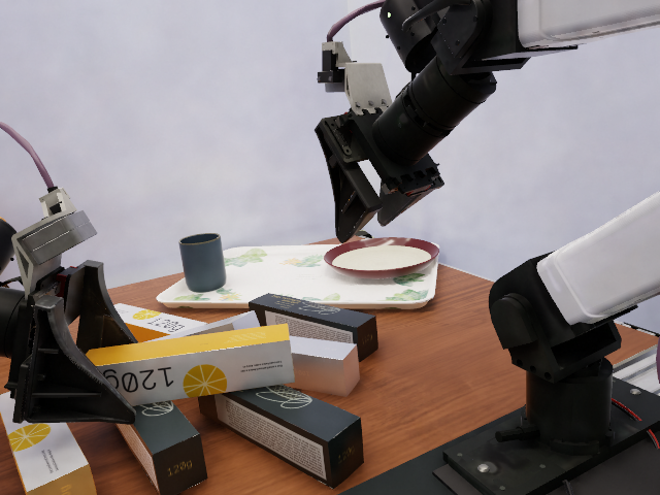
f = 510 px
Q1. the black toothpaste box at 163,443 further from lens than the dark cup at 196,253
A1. No.

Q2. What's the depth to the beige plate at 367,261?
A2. 93.2cm.

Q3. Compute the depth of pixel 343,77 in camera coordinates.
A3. 51.4cm.

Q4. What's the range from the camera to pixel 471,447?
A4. 40.6cm.

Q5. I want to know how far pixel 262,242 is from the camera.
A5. 111.8cm.

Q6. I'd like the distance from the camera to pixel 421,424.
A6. 46.8cm.

